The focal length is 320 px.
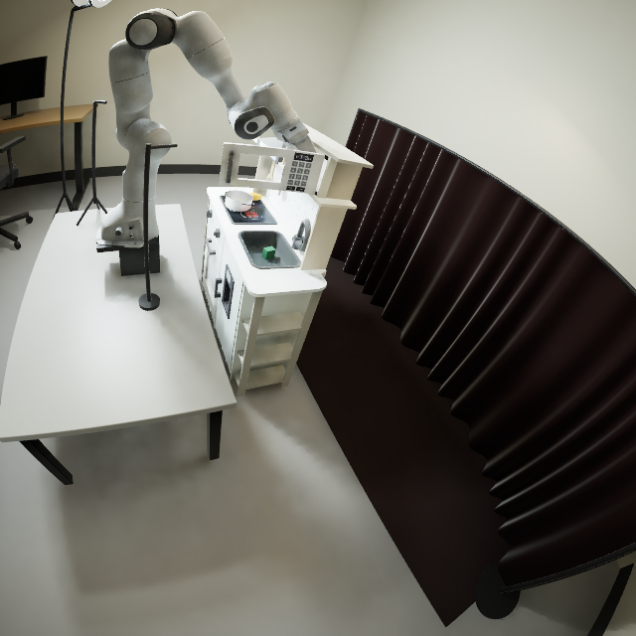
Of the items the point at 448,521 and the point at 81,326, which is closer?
the point at 81,326

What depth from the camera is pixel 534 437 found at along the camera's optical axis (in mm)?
1038

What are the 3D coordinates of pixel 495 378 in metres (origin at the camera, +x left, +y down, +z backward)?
(-0.789, 0.267, -1.273)

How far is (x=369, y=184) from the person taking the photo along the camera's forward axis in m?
1.892

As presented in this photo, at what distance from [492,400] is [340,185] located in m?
1.174

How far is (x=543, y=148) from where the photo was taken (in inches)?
51.28

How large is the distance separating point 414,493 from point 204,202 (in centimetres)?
249.2

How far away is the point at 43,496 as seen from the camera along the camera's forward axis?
2.268 ft

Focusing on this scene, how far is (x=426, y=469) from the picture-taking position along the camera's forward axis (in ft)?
4.032

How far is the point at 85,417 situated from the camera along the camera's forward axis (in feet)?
1.941

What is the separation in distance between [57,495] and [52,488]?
0.033m

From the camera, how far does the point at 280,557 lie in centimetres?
84.3

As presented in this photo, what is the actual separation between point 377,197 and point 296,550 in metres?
1.805

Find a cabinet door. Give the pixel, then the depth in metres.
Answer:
(225, 317), 1.245 metres

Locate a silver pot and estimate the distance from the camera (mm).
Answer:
(234, 197), 1289 mm

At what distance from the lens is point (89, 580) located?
0.571m

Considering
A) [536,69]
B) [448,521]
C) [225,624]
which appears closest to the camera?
[225,624]

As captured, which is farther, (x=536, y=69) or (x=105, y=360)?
(x=536, y=69)

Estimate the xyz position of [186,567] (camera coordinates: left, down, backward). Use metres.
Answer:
(0.406, 0.771, -0.729)
